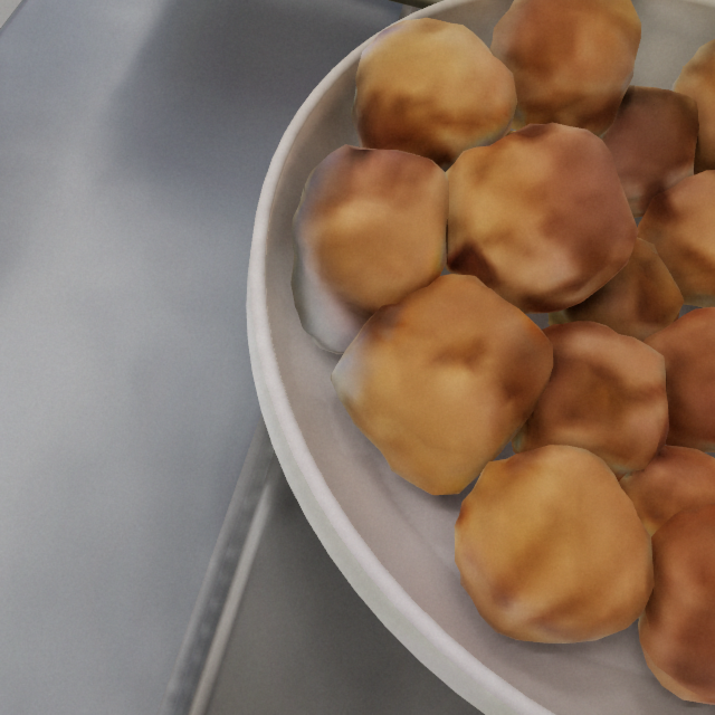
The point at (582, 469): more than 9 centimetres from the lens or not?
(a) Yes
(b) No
a
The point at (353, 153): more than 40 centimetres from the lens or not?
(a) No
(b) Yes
a
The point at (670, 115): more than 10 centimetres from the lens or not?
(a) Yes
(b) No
a
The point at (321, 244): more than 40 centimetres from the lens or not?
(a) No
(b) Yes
a
